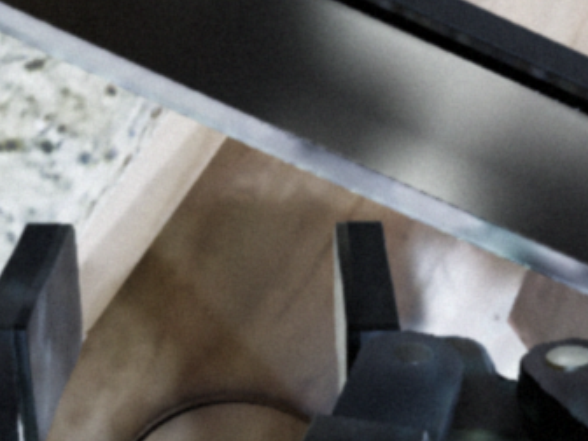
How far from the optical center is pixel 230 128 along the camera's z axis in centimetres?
21.4

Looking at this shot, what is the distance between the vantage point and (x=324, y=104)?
8.42 inches

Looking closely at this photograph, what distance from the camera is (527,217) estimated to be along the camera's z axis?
0.214 meters

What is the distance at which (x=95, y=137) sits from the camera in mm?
507

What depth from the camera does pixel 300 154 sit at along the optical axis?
0.214 metres

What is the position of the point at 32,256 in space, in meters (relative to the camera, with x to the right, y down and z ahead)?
(-0.037, 0.005, 0.176)

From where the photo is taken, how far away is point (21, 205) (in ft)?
1.678

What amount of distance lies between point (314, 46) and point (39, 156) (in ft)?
1.032

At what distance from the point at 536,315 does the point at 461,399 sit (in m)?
0.225

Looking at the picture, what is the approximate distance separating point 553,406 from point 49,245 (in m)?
0.080

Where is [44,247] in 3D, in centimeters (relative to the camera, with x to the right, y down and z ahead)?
(-3.6, 0.4, 17.9)

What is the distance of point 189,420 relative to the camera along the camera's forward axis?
4.312 feet

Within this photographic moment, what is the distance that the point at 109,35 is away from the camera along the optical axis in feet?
0.703

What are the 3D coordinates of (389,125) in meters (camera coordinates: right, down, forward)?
(0.017, -0.017, 0.214)

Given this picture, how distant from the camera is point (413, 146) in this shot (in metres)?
0.214
